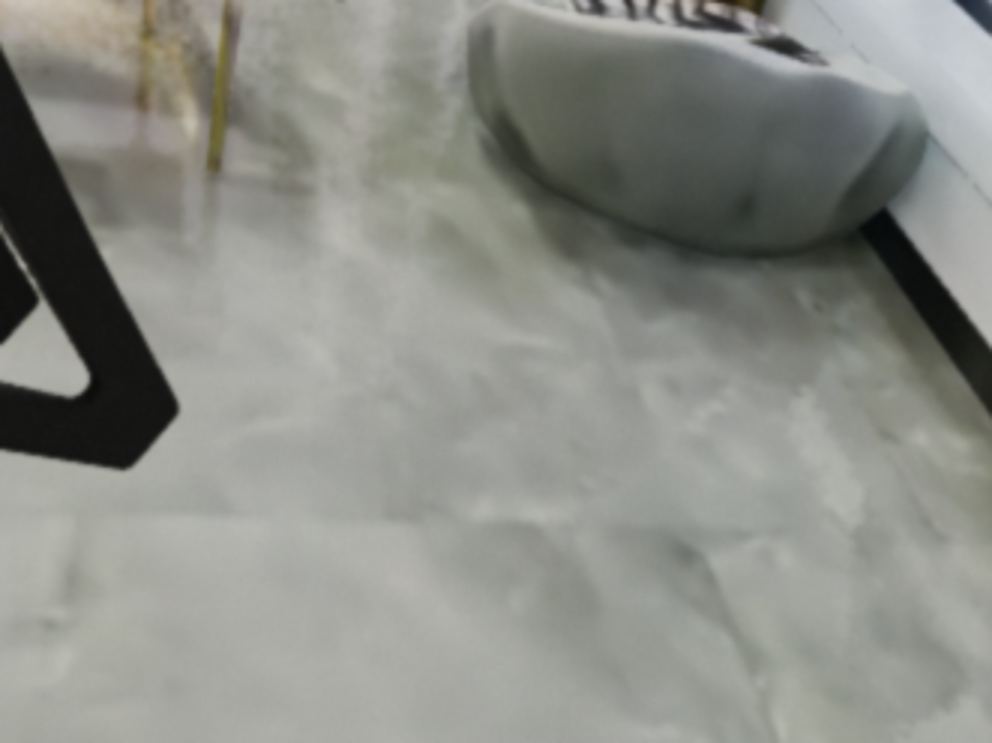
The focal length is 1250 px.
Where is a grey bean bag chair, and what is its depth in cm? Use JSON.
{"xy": [747, 112], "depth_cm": 216.0}
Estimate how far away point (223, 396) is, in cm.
166.8
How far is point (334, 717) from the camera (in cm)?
132.4
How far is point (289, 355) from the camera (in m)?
1.779
